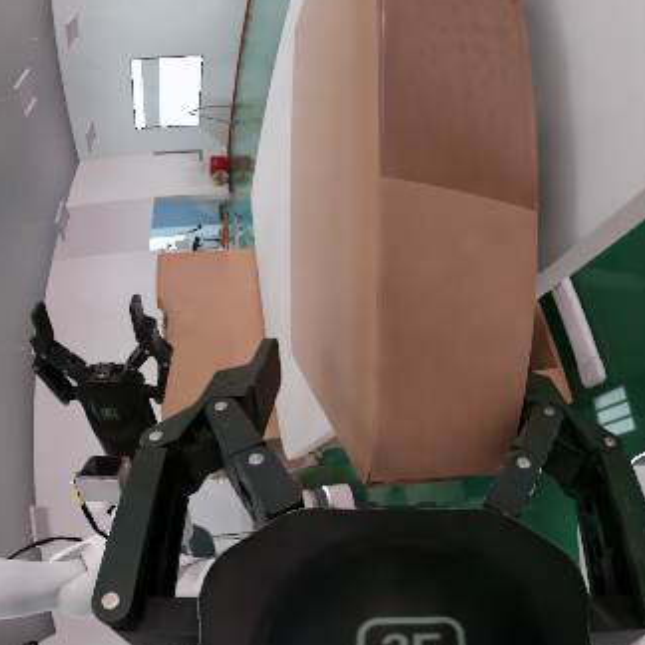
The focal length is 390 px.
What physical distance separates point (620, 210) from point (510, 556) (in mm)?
98

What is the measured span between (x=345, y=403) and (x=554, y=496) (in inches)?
40.02

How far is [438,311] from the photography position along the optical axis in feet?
0.327

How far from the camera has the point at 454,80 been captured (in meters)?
0.090

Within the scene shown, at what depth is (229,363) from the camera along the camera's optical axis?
2.279 feet

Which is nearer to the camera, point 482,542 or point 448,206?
point 482,542

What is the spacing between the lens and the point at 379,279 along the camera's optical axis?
9.7 cm

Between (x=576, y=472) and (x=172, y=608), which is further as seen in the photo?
(x=576, y=472)

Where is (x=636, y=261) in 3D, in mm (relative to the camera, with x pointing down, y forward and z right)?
(-148, 626, 639)

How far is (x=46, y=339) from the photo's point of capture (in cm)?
30.5

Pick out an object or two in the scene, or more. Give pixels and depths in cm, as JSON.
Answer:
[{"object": "small brown cardboard box", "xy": [448, 200], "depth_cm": 9.5}]

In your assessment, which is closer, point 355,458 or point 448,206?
point 448,206

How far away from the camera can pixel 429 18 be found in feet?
0.279

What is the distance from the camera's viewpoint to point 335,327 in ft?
0.449

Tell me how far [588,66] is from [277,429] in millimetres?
660

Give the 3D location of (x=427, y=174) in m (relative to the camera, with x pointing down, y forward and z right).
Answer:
(-0.038, 0.093, 0.026)

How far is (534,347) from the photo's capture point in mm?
910

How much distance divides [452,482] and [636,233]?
3.445ft
